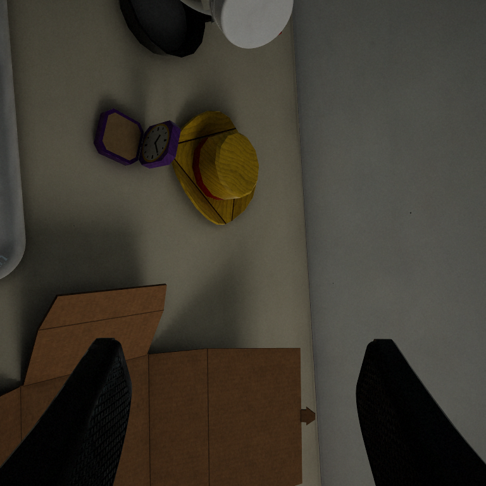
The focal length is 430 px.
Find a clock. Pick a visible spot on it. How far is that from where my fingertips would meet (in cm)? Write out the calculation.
Where the fingertips would meet: pixel (242, 368), depth ≈ 11.0 cm
Clock: pixel (165, 136), depth ≈ 40.1 cm
Forward = object depth − fingertip depth = 40.1 − 11.0 = 29.1 cm
Right of the fingertips ≈ -7.2 cm
Down from the fingertips ≈ -13.1 cm
Total distance = √(forward² + right² + down²) = √(29.1² + (-7.2)² + (-13.1)²) = 32.7 cm
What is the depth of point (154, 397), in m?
0.437
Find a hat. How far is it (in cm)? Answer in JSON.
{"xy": [224, 180], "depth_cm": 46.7}
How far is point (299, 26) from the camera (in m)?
0.644
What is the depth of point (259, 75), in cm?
58.6
